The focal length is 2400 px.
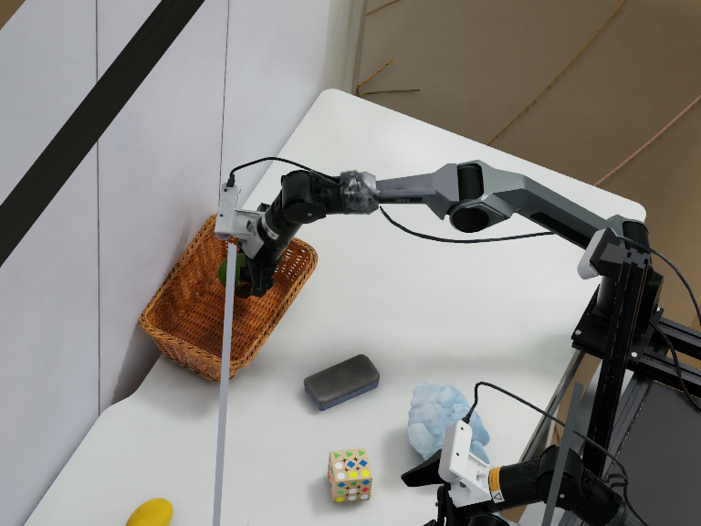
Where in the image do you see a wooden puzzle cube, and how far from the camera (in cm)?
(354,482), 353.7 cm

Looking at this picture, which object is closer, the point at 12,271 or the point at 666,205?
the point at 12,271

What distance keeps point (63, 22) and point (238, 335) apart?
921 mm

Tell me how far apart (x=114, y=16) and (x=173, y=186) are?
0.529 meters

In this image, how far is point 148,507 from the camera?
3.475 m

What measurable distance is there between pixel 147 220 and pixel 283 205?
203 millimetres

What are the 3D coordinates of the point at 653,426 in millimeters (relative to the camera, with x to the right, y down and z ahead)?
(465, 252, 3691)

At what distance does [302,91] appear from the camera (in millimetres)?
4048

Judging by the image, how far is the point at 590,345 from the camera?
3.750 meters

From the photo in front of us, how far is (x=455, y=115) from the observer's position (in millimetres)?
5191

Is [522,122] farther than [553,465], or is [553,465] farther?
[522,122]

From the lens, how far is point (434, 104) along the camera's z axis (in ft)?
17.087

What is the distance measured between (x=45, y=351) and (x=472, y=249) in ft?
2.881

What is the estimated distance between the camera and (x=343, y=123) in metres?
4.093

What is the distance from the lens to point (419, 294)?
3.852m

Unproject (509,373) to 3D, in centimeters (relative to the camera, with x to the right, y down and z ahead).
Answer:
(24.9, 17.2, 375.9)

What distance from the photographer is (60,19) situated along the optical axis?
9.612 feet
